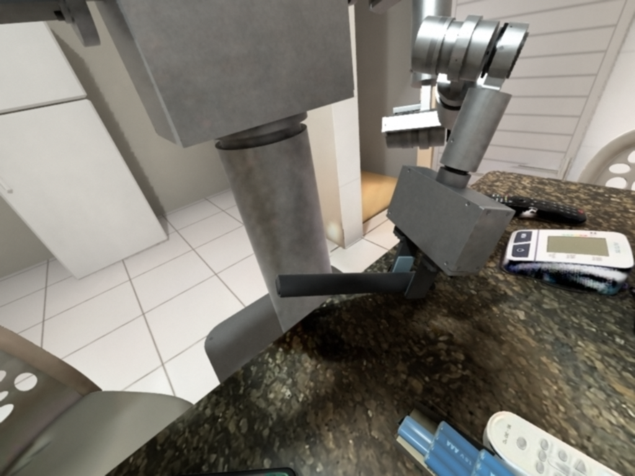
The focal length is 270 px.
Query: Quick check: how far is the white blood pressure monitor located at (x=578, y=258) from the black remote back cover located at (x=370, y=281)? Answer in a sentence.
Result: The estimated distance from the black remote back cover located at (x=370, y=281) to the white blood pressure monitor located at (x=578, y=258) is 28.6 cm.
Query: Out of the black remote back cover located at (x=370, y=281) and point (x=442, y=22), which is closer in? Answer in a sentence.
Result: Measured from the camera, the closer of the black remote back cover located at (x=370, y=281) and point (x=442, y=22) is point (x=442, y=22).
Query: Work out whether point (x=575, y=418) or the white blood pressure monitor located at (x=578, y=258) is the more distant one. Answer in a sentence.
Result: Of point (x=575, y=418) and the white blood pressure monitor located at (x=578, y=258), the one farther from the camera is the white blood pressure monitor located at (x=578, y=258).
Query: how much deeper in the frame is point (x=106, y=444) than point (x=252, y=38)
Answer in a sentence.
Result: Point (x=106, y=444) sits deeper in the scene than point (x=252, y=38), by 29.2 cm.
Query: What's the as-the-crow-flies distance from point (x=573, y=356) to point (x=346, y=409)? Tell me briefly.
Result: Between point (x=573, y=356) and point (x=346, y=409), the distance is 26.8 cm.
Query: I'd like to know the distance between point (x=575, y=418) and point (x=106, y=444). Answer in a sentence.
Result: Measured point to point, point (x=575, y=418) and point (x=106, y=444) are 86.2 cm apart.
